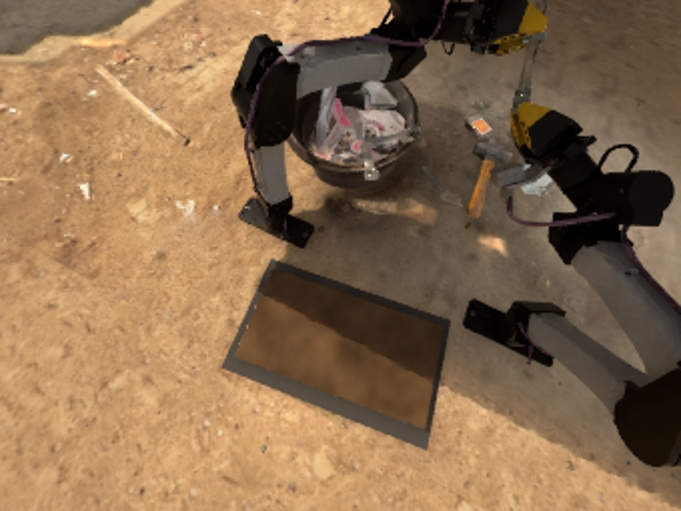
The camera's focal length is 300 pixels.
Estimate the actual length of the flat rectangular panel. The real-world length of the flat rectangular panel comes to approximately 45.7 cm.
The flat rectangular panel seen at (339,403) to the crumpled white pink sheet seen at (389,121), how far? The distance separating the flat rectangular panel seen at (339,403) and the crumpled white pink sheet seen at (389,121) is roughly 71.4 cm.
Ranking the crumpled white pink sheet and the flat rectangular panel by distance from the camera, which comes out farther? Comparing how far the crumpled white pink sheet and the flat rectangular panel are from the camera, the farther is the crumpled white pink sheet.
